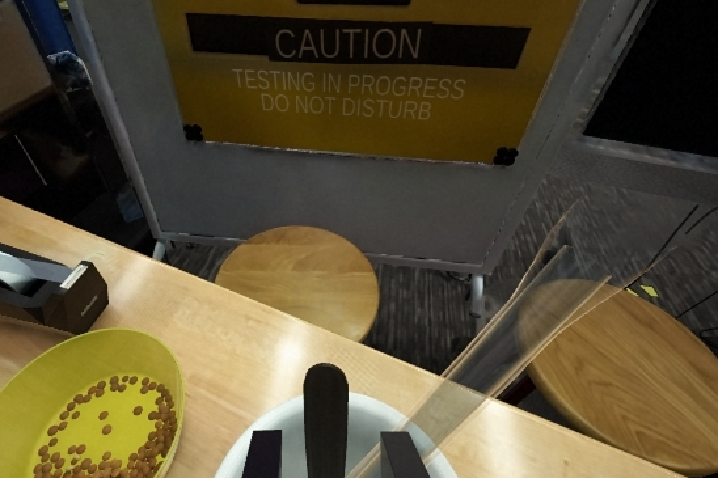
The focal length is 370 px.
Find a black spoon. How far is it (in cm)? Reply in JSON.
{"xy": [330, 456], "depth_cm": 12.7}
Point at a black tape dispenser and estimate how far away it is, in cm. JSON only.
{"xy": [8, 274], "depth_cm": 28.9}
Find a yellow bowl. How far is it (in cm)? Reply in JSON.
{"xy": [41, 394], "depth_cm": 25.0}
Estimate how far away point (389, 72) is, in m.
0.851
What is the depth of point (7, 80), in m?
1.171
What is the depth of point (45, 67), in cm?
127.6
